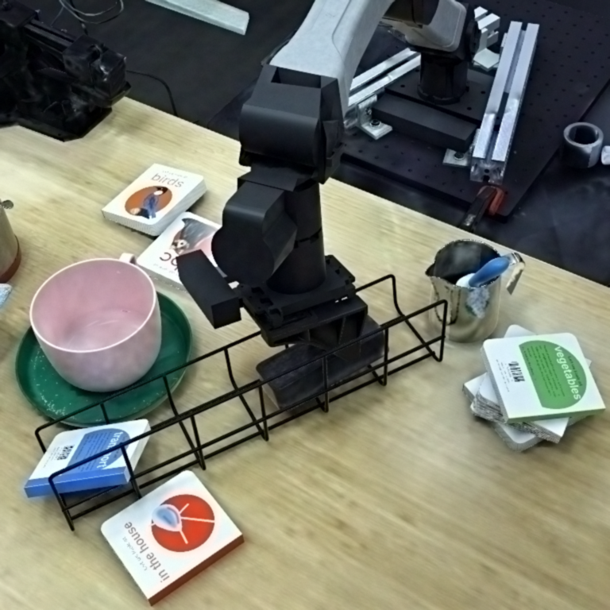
Prompt: For this image, determine the depth of the white board book @ (192, 538).
Response: about 884 mm

Prompt: i need the depth for the pink cup @ (94, 297)
Response: about 1050 mm

Prompt: depth of point (478, 5)
Response: about 1500 mm

Prompt: Please verify whether the lens is less than 360 mm from the black wire rack @ (324, 355). (Y/N)
Response: N

